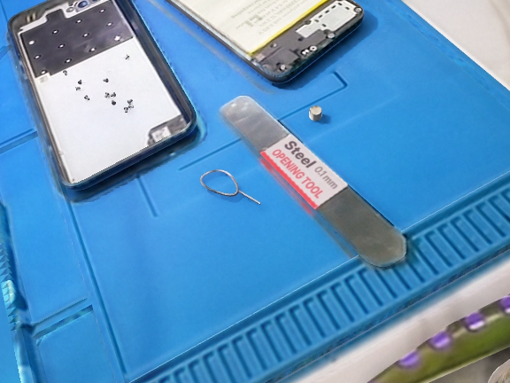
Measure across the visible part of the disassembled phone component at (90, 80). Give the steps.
Physical span ≈ 7.9 cm
Opposite edges: (34, 110), (157, 45)
Apparent span = √((157 − 34)² + (110 − 45)²) = 139 px
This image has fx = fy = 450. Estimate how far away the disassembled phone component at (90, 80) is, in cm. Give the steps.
Depth = focal length × physical span / apparent span = 450 × 7.9 / 139 = 25.6 cm
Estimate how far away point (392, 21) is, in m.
0.26
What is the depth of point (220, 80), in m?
0.26
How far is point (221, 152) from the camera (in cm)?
22.9
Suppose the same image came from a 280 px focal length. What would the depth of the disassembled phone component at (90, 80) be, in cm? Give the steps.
Depth = focal length × physical span / apparent span = 280 × 7.9 / 139 = 15.9 cm
